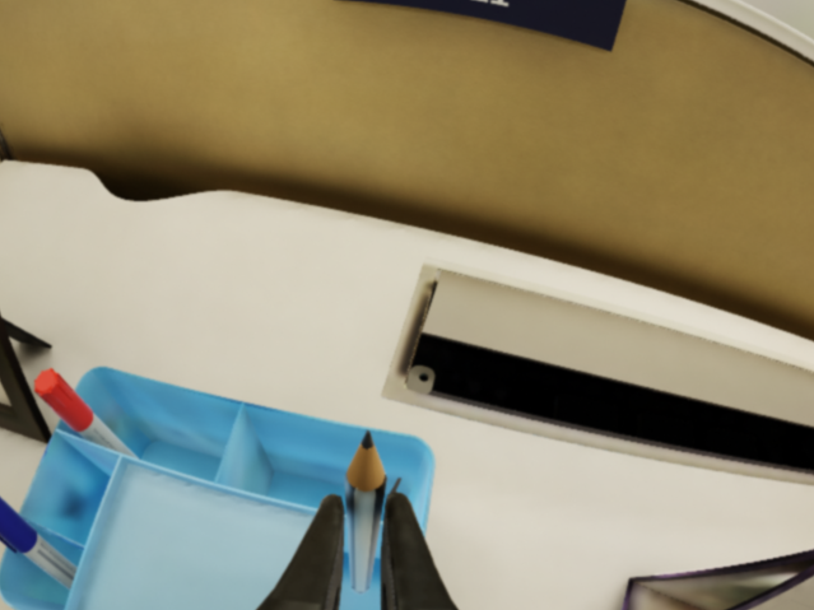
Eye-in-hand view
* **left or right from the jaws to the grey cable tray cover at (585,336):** Right
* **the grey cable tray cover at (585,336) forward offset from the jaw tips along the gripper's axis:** 9 in
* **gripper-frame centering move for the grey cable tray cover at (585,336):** 6 in to the right and 4 in down
